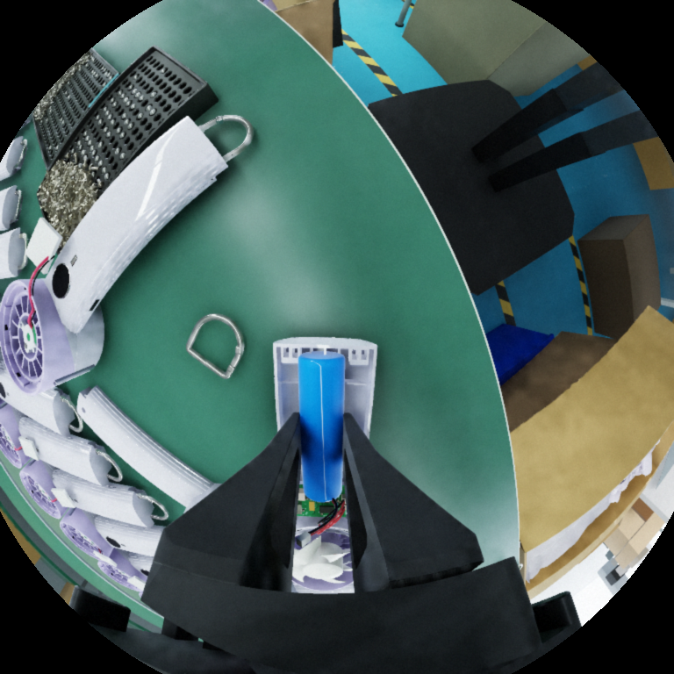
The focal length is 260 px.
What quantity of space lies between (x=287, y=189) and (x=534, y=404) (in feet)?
2.447

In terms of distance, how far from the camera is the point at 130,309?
0.386ft

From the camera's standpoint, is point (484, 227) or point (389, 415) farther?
point (484, 227)

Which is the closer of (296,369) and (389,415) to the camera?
(296,369)

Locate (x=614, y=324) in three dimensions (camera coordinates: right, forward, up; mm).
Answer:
(1392, 775, 64)

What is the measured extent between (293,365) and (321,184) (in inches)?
3.31

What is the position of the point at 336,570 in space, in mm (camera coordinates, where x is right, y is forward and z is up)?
(0, 114, -141)

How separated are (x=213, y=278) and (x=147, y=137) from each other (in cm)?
8.8

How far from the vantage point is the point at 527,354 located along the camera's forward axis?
2.358ft

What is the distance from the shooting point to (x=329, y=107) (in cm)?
9.6

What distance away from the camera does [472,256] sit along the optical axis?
604 mm

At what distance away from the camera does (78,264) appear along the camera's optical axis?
0.250 ft

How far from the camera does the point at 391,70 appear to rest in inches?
25.60

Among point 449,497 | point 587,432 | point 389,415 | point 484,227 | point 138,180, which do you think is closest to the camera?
point 138,180

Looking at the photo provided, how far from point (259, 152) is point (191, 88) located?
62 mm

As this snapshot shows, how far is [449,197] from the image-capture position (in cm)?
56.6

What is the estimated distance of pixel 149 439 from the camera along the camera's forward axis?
136 mm
